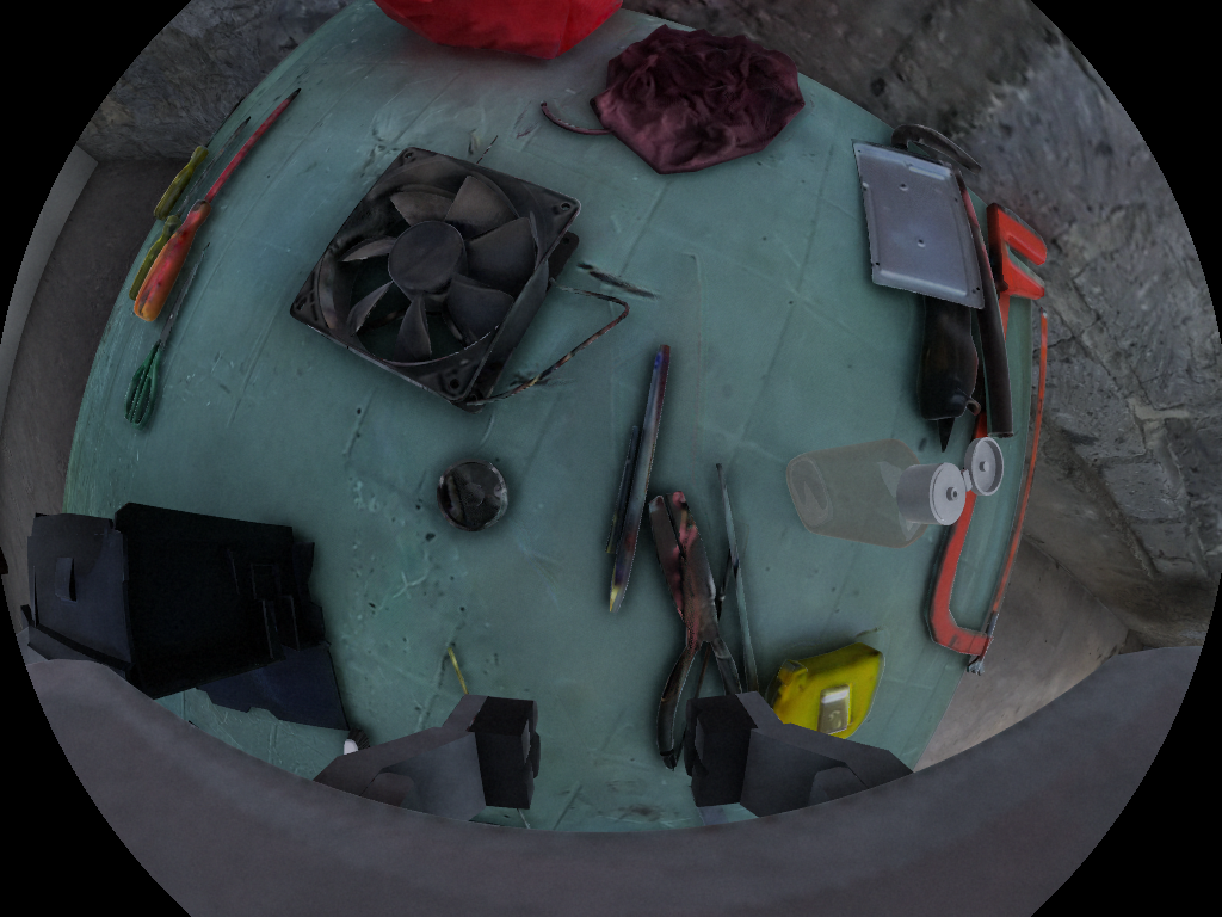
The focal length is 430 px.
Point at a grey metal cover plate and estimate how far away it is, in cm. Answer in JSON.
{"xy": [918, 214], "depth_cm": 23.2}
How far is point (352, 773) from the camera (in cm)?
4.0
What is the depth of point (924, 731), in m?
0.227
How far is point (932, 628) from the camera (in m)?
0.224
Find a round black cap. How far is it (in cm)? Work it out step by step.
Pixel: (470, 490)
Edge pixels: (473, 458), (473, 531)
Size in the image = 531 - 458 = 73 px
Real size ~ 3.6 cm
Depth = focal length * real size / size in the image = 430 * 3.6 / 73 = 21.2 cm
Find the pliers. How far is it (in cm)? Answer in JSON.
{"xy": [695, 568], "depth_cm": 21.2}
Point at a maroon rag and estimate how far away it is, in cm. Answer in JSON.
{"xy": [696, 99], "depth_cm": 21.4}
